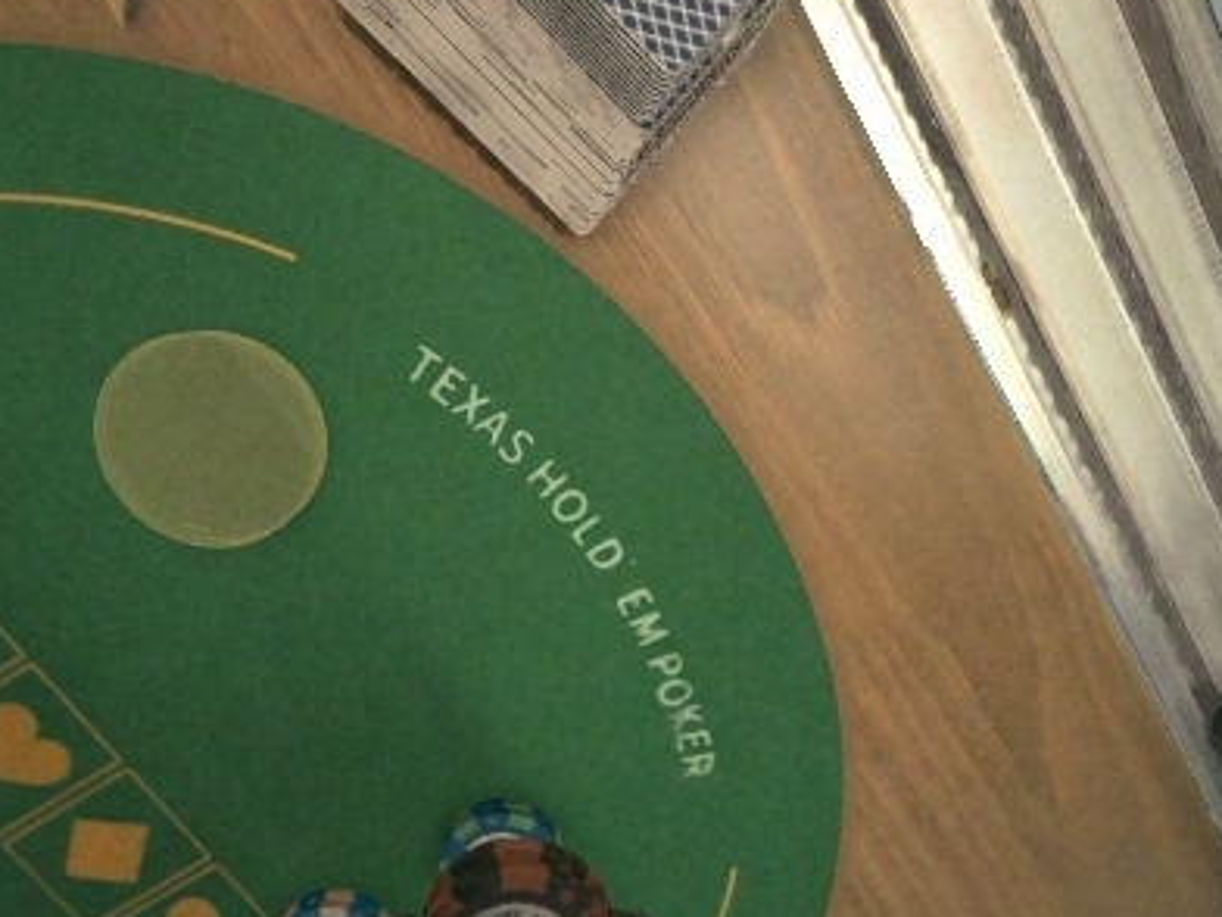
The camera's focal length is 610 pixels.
Query: How far is the clear round disc seen at column 176, row 413 from where the picture was taken? Use inches. Leave out the unit.
Result: 6.4
Query: Planning a pinch grasp on the clear round disc seen at column 176, row 413: how wide is it? Use inches. Leave out the unit.
Result: 2.4
